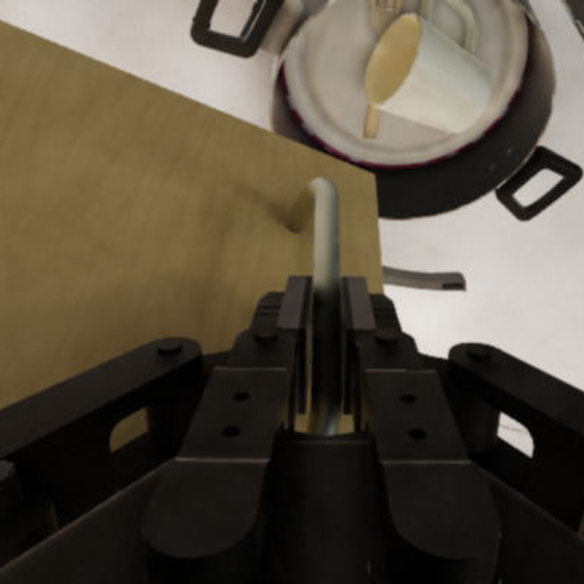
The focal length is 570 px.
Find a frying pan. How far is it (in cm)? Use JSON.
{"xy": [438, 278], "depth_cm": 72.2}
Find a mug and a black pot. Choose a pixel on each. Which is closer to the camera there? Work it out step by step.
Mug: at (447, 100), depth ≈ 47.7 cm
Black pot: at (517, 130), depth ≈ 55.2 cm
Compare the depths: 47.7 < 55.2
Answer: mug
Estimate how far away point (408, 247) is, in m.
0.774
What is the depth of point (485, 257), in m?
0.793
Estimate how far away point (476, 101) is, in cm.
48.9
